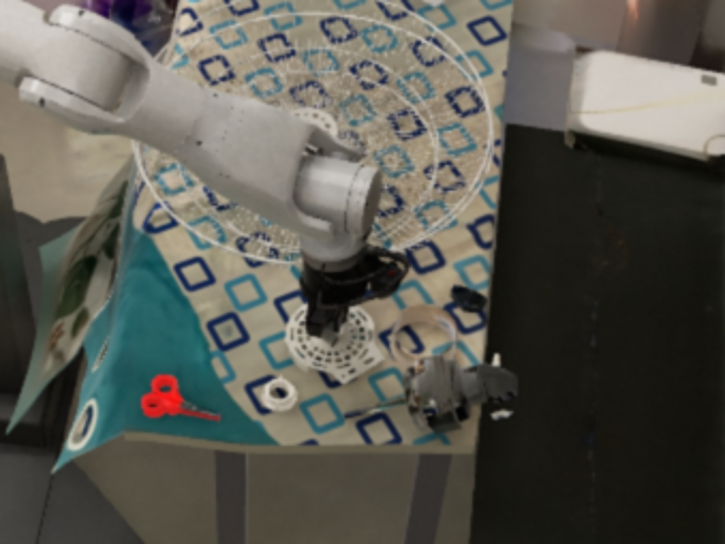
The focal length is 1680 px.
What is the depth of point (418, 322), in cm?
211.9
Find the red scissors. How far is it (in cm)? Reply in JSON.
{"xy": [170, 399], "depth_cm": 206.6}
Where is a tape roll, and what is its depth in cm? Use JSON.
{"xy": [426, 313], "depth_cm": 210.2}
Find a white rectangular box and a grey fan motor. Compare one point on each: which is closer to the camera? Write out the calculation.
White rectangular box: at (657, 103), depth ≈ 239.6 cm
Grey fan motor: at (445, 397), depth ≈ 195.8 cm
Compare the depths: 195.8 < 239.6
Answer: grey fan motor
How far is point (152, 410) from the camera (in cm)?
205.8
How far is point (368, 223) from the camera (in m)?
1.848
